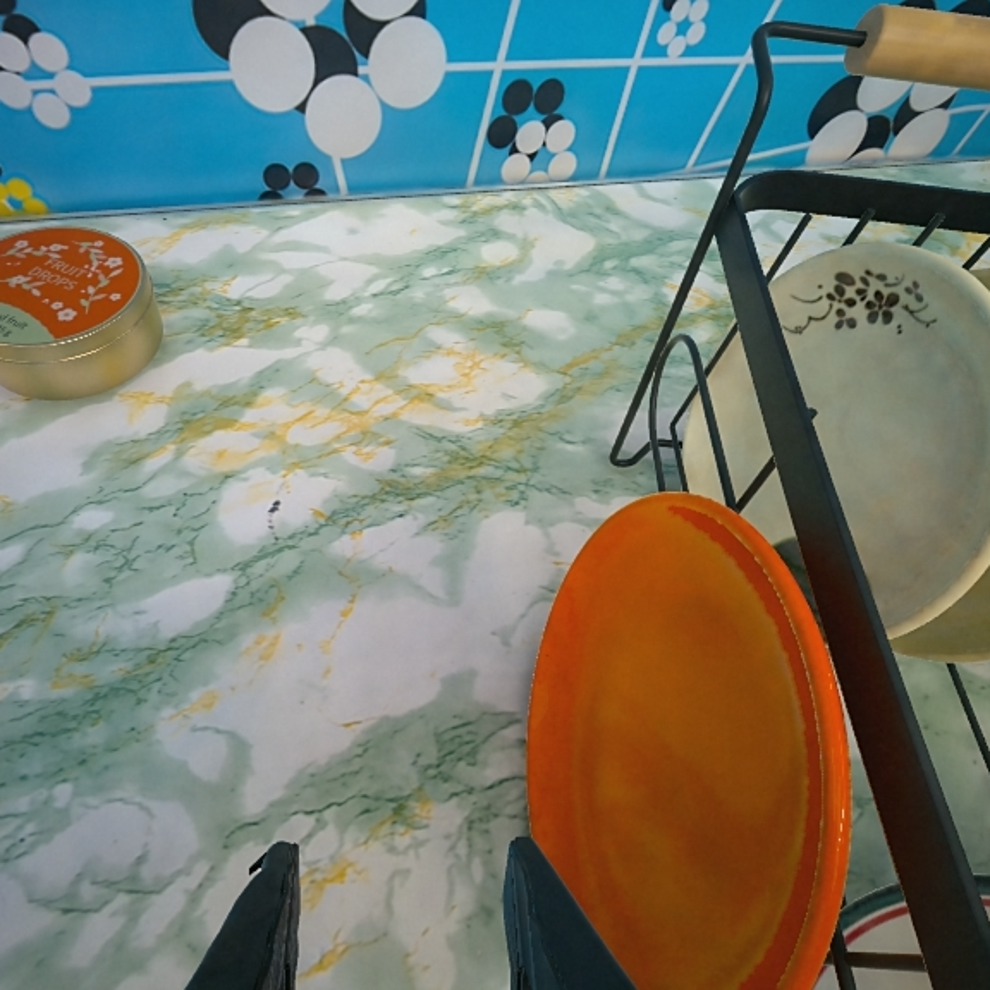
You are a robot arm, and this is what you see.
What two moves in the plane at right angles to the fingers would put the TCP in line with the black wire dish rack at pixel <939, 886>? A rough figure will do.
Right: 9 cm; down: 1 cm.
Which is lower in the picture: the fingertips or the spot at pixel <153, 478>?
The fingertips.
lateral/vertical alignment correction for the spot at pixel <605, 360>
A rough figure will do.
Right: 13 cm; up: 2 cm.
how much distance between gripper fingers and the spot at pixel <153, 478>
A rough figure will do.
Approx. 27 cm.
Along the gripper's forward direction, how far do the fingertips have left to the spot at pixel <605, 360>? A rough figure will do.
Approx. 33 cm.
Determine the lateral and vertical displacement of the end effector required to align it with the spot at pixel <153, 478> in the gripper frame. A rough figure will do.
Left: 12 cm; down: 2 cm.
